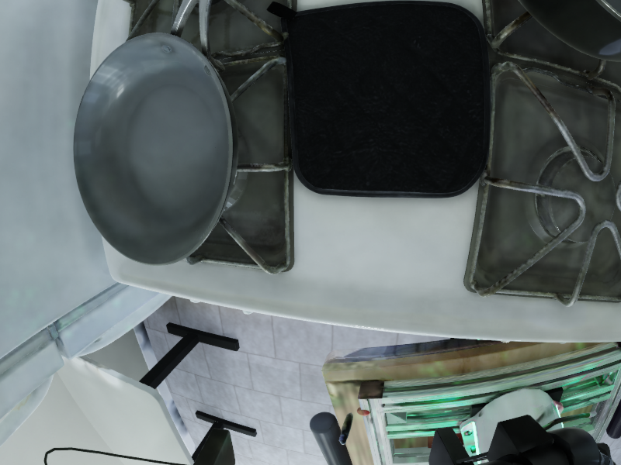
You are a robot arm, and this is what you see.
<question>Is the grate at <508, 67> located more distant from the camera compared to the black saucepan at <566, 20>?</question>
<answer>Yes</answer>
<question>Is point <369, 404> located more distant from the camera compared to the black oven mat at <366, 129>?</question>
<answer>Yes</answer>
<question>Is point <226, 91> located more distant from the camera compared to the pale grey panel at <15, 388>?</question>
<answer>No</answer>
<question>Is the grey frying pan at <150, 120> located more distant from the camera compared to point <385, 335>?</question>
<answer>No</answer>
